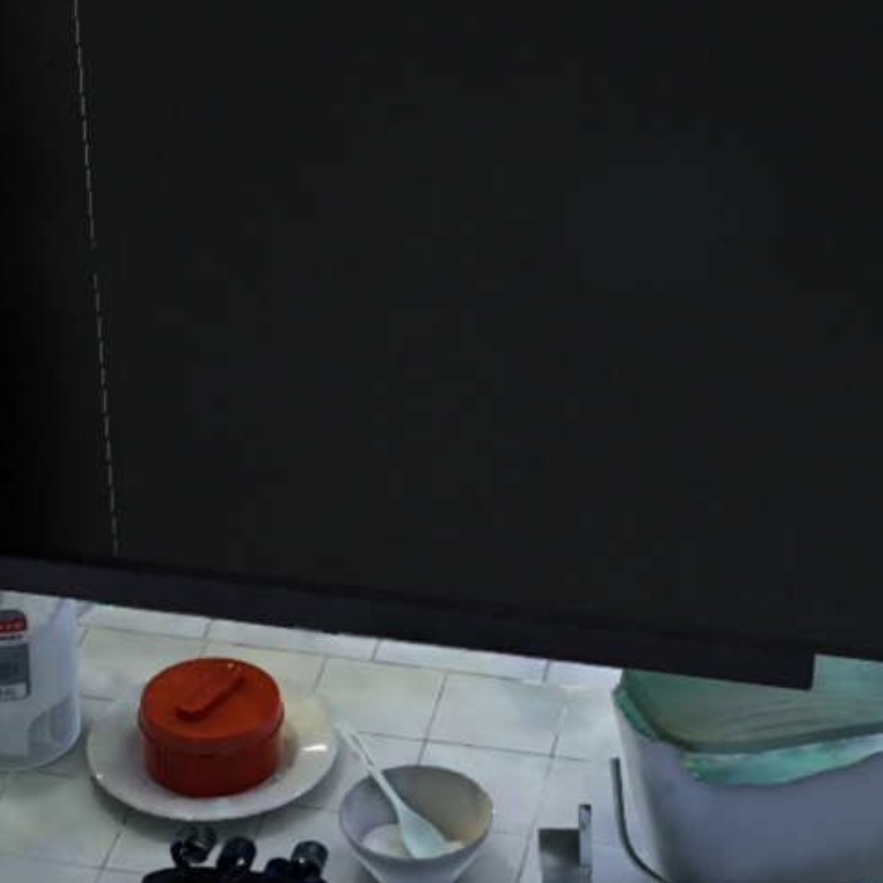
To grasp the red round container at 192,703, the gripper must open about 0.12 metres.
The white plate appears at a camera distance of 2.57 metres.
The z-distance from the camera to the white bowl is 2.53 metres.
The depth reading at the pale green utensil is 2.51 metres.
